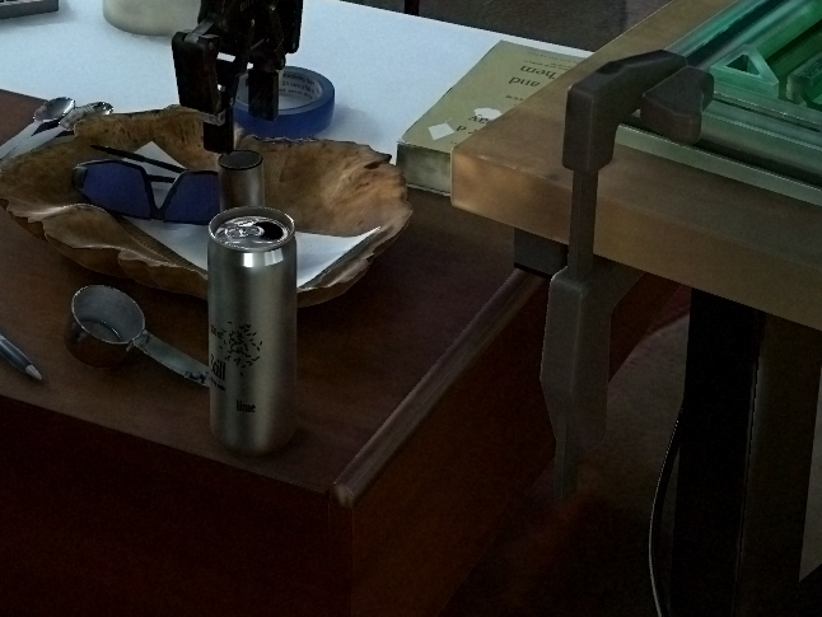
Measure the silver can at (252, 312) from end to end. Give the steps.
Actual span ≈ 16.2 cm
Edge pixels: (252, 206), (252, 455)
Apparent span = 455 − 206 = 249 px
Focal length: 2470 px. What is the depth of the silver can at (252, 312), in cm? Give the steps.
Depth = focal length × actual span / apparent span = 2470 × 16.2 / 249 = 160.7 cm
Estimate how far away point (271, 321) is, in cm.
155.5
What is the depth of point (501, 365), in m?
1.757
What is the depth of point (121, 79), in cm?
210.7
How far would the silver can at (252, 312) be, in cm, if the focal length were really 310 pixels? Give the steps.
Depth = focal length × actual span / apparent span = 310 × 16.2 / 249 = 20.2 cm
